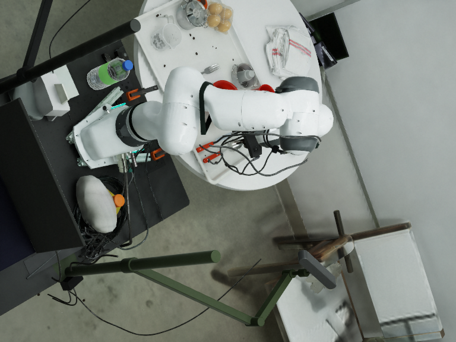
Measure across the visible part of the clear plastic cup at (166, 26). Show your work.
True size ≈ 11.9 cm
Edge pixels: (166, 14), (166, 48)
Size in pixels = 48 − 14 = 34 px
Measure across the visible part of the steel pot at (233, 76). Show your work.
True size ≈ 10.2 cm
Edge pixels: (241, 63), (246, 88)
Size in pixels = √((246 − 241)² + (88 − 63)²) = 25 px
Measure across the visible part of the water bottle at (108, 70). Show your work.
True size ≈ 6.4 cm
Edge pixels: (105, 63), (114, 83)
Size in pixels = √((114 − 105)² + (83 − 63)²) = 22 px
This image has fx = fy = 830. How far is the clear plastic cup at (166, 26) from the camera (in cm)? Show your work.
Distance = focal length × true size / size in pixels = 830 × 11.9 / 34 = 290.5 cm
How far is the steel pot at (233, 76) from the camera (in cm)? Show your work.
Distance = focal length × true size / size in pixels = 830 × 10.2 / 25 = 338.6 cm
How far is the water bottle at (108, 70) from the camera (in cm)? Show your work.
Distance = focal length × true size / size in pixels = 830 × 6.4 / 22 = 241.5 cm
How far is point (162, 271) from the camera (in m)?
3.67
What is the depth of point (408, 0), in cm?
329.0
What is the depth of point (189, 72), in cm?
227.8
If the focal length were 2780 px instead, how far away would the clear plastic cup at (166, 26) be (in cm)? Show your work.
Distance = focal length × true size / size in pixels = 2780 × 11.9 / 34 = 973.0 cm
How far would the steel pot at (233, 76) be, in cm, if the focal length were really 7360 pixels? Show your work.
Distance = focal length × true size / size in pixels = 7360 × 10.2 / 25 = 3002.9 cm
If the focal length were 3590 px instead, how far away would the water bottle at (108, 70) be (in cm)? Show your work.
Distance = focal length × true size / size in pixels = 3590 × 6.4 / 22 = 1044.4 cm
